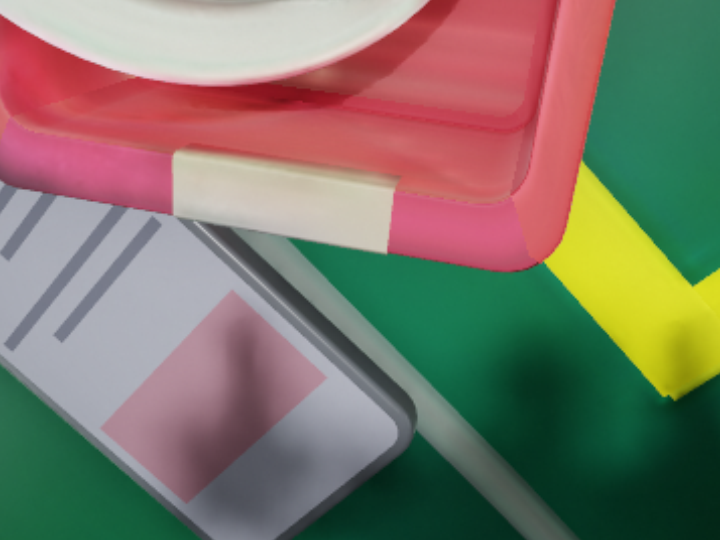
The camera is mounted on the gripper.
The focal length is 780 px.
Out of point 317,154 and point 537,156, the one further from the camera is point 317,154.
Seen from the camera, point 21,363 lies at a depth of 20cm.
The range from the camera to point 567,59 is 10cm.
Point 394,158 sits 13cm from the camera.
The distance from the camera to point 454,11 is 15cm.
